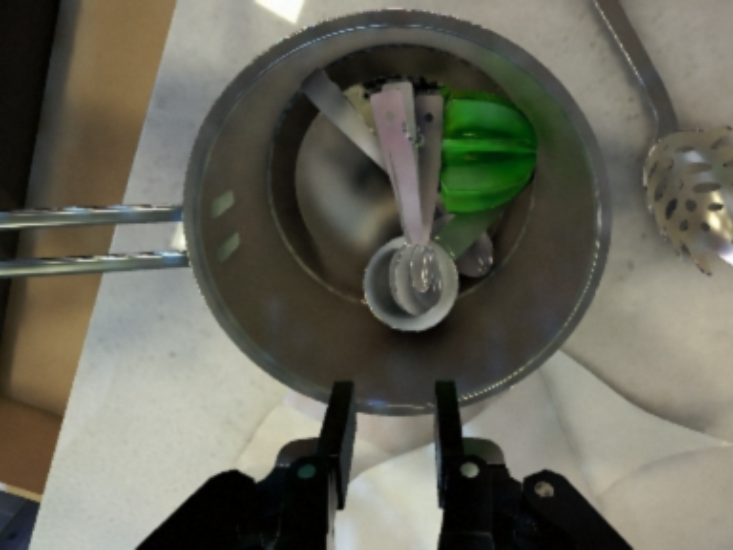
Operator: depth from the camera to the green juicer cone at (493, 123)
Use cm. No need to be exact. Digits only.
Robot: 21
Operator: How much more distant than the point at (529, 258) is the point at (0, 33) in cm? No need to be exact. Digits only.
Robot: 13
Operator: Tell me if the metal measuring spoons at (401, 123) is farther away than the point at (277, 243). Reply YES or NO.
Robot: NO
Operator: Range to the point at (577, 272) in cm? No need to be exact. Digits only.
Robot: 19
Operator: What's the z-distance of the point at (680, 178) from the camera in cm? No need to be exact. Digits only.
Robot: 26
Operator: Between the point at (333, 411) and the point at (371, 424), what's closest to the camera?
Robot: point at (333, 411)
